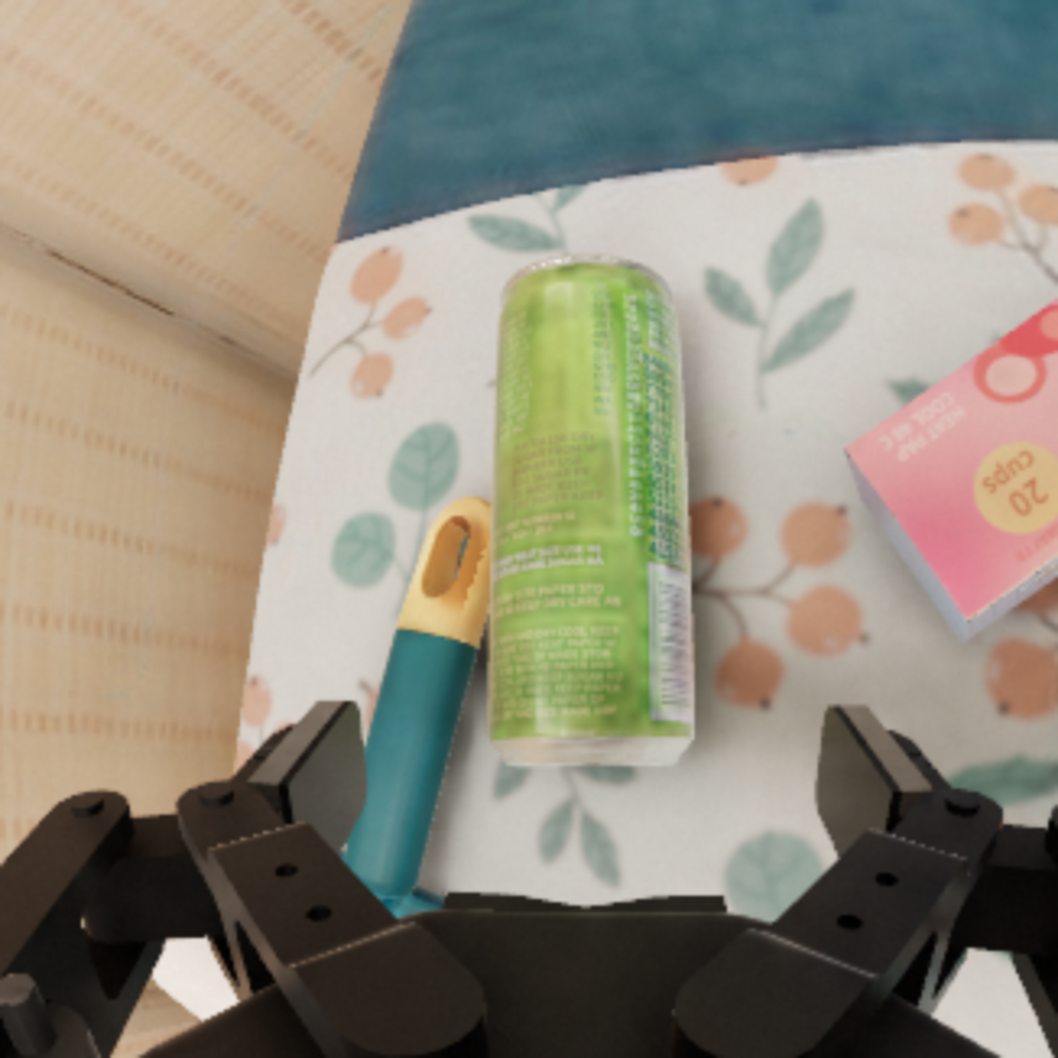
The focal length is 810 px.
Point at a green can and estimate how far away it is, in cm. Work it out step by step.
Position in the image: (608, 316)
Edge pixels: (490, 509), (687, 509)
Apparent size = 687 − 490 = 197 px
Actual size ≈ 5.4 cm
Depth = focal length × actual size ÷ apparent size = 810 × 5.4 ÷ 197 = 22.2 cm
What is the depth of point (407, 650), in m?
0.259
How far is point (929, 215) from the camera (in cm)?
22.7
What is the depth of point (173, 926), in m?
0.098
